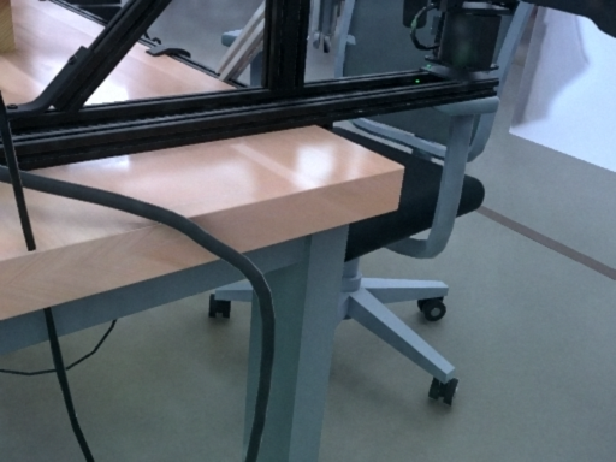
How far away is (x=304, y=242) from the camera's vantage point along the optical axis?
534 mm

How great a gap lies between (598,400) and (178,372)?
3.360 feet

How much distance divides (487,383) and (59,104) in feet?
4.493

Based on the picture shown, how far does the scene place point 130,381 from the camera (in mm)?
1513

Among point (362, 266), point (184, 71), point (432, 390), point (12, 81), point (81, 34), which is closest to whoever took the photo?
point (12, 81)

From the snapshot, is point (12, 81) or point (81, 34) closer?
point (12, 81)

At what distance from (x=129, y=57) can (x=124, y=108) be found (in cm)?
27.5

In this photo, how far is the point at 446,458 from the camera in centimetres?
138.7

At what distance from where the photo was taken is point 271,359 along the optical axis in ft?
1.522

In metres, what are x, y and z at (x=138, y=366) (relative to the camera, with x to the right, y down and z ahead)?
(-0.404, 0.323, 1.565)

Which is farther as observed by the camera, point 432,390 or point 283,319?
point 432,390

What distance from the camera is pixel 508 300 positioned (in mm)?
1989

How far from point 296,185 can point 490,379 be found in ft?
4.300

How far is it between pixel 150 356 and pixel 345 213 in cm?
120.7

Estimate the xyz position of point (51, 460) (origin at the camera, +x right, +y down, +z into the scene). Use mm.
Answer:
(-506, 452, 1291)

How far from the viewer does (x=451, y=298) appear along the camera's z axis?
1.966 meters

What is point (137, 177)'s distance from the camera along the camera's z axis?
1.540 feet

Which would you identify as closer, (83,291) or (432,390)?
(83,291)

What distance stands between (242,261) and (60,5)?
83.5 centimetres

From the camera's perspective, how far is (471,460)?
4.561 feet

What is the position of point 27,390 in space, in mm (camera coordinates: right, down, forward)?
(-626, 355, 1459)

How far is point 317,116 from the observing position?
2.033 feet

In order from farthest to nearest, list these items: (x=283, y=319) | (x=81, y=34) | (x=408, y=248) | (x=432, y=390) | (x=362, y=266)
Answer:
(x=362, y=266)
(x=432, y=390)
(x=408, y=248)
(x=81, y=34)
(x=283, y=319)
